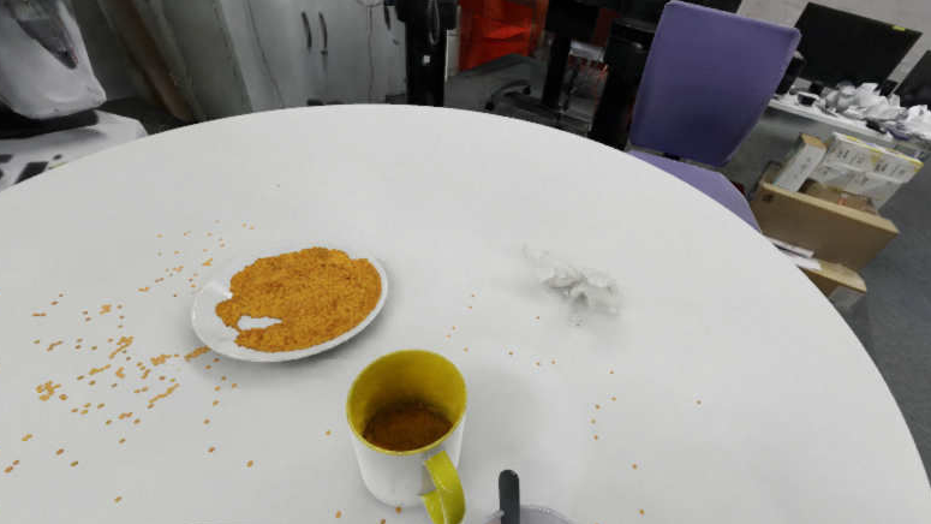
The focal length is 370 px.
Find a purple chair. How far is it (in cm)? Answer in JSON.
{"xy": [687, 69], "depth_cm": 133.5}
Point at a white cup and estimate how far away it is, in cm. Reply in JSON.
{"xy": [393, 428], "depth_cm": 30.2}
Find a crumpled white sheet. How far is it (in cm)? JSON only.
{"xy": [582, 281], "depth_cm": 49.1}
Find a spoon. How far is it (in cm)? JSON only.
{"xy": [508, 482], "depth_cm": 20.7}
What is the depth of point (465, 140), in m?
0.842
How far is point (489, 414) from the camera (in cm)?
36.2
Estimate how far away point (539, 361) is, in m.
0.419
